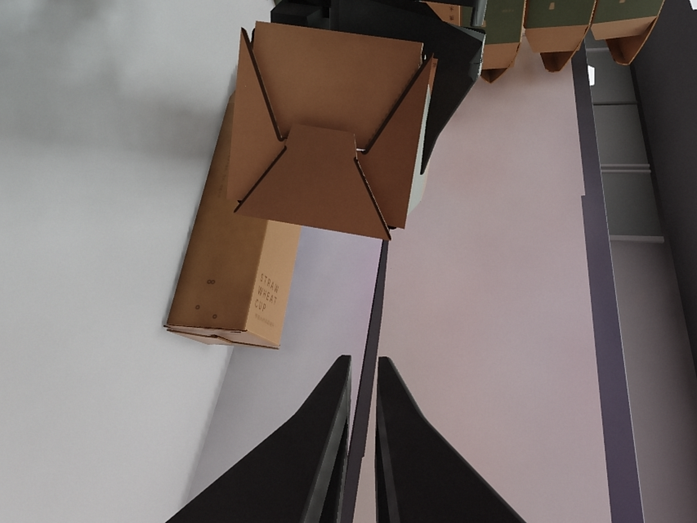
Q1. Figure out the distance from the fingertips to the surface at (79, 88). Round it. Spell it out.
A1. twenty-five centimetres

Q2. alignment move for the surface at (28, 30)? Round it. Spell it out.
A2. seventeen centimetres to the left / eight centimetres up

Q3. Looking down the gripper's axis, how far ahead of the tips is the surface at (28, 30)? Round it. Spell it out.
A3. sixteen centimetres

